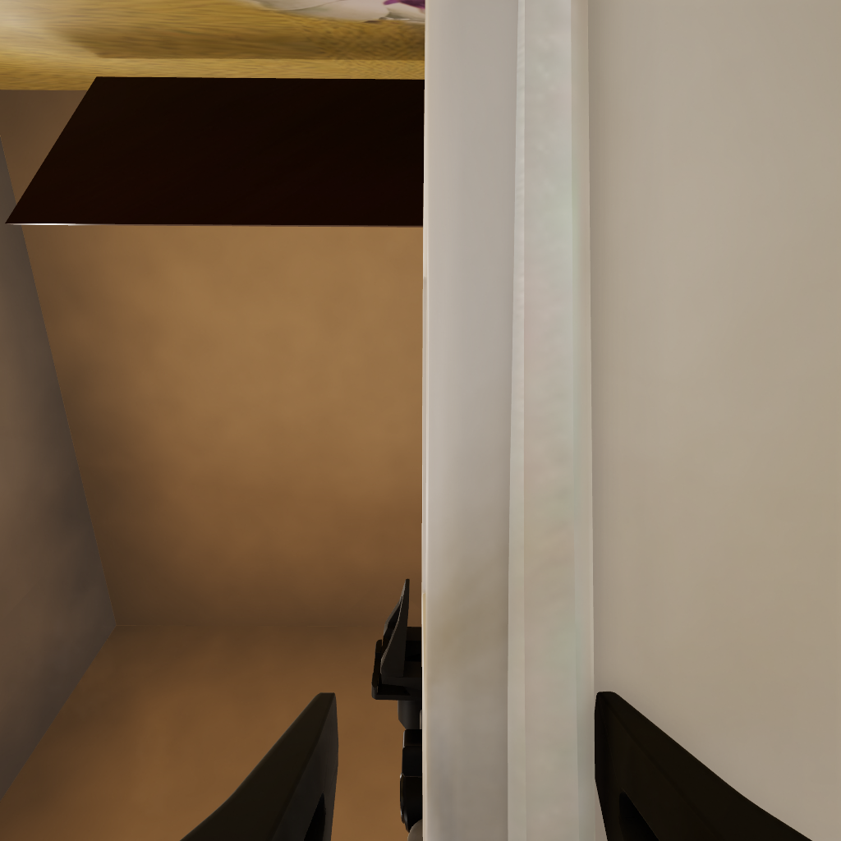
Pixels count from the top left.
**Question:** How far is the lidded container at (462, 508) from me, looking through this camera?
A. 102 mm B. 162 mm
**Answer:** A.

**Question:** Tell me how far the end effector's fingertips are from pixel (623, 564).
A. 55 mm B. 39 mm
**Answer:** B.

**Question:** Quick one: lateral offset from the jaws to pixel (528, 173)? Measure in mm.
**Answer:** Right 10 mm.

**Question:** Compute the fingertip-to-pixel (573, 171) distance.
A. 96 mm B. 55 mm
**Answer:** A.

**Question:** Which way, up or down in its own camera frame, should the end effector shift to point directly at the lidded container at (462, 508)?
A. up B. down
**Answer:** A.

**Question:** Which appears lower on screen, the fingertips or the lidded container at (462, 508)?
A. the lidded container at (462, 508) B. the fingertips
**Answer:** B.

